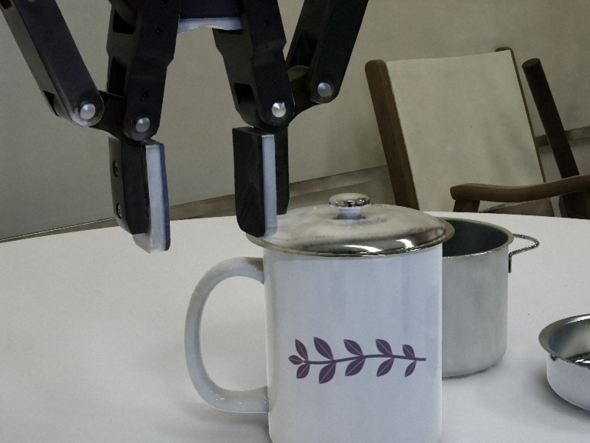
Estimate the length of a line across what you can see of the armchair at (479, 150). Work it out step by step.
Real size ≈ 29.3 cm
Edge pixels: (470, 55), (486, 209)
Size in the image = √((486 - 470)² + (209 - 55)²) = 155 px
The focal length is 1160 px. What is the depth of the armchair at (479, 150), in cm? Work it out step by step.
Distance from the camera = focal length · real size / size in the image = 1160 · 29.3 / 155 = 219.3 cm
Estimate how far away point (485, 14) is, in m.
2.283
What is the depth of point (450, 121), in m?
2.129
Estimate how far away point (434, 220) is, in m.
0.528
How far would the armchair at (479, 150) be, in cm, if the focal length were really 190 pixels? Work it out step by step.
Distance from the camera = focal length · real size / size in the image = 190 · 29.3 / 155 = 35.9 cm
